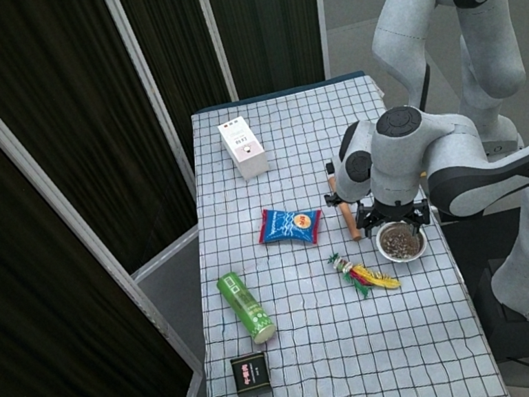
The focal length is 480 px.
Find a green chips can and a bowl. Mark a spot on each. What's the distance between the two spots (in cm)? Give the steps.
Green chips can: at (245, 304), depth ≈ 125.3 cm
Bowl: at (415, 247), depth ≈ 132.5 cm
Gap across the image ≈ 49.2 cm
Depth gap = 132.5 - 125.3 = 7.2 cm
Straight-line distance = √(gap across the image² + depth gap²) = √(49.2² + 7.2²) = 49.7 cm
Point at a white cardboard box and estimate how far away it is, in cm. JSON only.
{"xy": [252, 156], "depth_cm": 154.0}
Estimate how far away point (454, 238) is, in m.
1.900
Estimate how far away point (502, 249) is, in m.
1.837
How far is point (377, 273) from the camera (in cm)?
130.0
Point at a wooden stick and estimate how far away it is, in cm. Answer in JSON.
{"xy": [351, 227], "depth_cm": 138.9}
